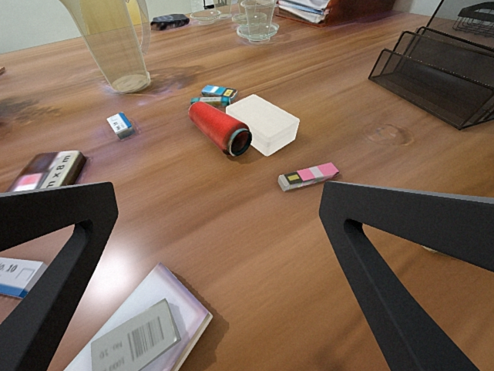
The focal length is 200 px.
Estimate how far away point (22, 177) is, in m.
0.277
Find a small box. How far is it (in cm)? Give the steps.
Location: (135, 353)
Edge pixels: (113, 328), (142, 368)
Size in pixels = √((142 − 113)² + (368 − 328)²) = 49 px
Physical size ≈ 3.3 cm
Distance from the camera = focal length × physical size ÷ size in pixels = 200 × 3.3 ÷ 49 = 13.5 cm
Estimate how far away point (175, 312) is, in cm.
15.9
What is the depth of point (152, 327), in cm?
14.4
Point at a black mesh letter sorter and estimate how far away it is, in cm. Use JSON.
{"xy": [452, 87], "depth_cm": 29.3}
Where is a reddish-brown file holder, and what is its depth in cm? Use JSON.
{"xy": [334, 3], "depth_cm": 61.8}
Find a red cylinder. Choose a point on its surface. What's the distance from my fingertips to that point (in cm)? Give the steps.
Where the fingertips would meet: at (218, 199), depth ≈ 7.5 cm
Red cylinder: at (236, 143), depth ≈ 28.6 cm
Ahead = object depth − fingertip depth = 28.6 − 7.5 = 21.1 cm
Right of the fingertips ≈ 2.4 cm
Down from the fingertips ≈ -3.8 cm
Distance = √(ahead² + right² + down²) = √(21.1² + 2.4² + (-3.8)²) = 21.6 cm
